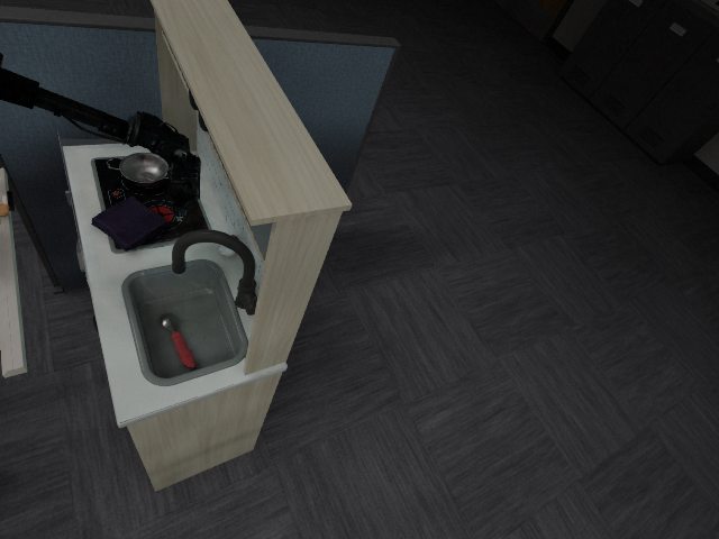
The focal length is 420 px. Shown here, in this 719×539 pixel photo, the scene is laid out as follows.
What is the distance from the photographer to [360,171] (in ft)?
7.320

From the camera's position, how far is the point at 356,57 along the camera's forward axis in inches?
46.77

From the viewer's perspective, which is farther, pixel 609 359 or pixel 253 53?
pixel 609 359

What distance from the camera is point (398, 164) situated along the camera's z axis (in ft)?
7.779

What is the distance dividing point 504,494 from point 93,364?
140.3 cm

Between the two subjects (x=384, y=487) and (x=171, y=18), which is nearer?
(x=171, y=18)

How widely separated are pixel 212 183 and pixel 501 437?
1.326 meters

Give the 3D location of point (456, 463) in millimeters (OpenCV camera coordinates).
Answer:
(335, 667, 1431)

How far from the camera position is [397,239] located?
2.001m

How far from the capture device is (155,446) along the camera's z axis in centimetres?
83.1

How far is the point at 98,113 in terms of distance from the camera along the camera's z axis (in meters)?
0.625

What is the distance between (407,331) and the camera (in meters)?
1.697

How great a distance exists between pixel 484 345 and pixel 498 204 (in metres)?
0.995

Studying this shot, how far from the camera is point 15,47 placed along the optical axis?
81.5cm

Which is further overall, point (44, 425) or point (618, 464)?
point (618, 464)

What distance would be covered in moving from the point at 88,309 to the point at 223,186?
826mm

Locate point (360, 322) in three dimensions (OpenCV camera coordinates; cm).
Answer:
(0.2, 21.3, 165.6)

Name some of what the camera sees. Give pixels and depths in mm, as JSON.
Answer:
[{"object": "folded purple towel", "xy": [124, 219], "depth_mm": 838}, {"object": "silver metal wok", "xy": [148, 170], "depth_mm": 955}, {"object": "red-handled spoon", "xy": [179, 340], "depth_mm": 803}]
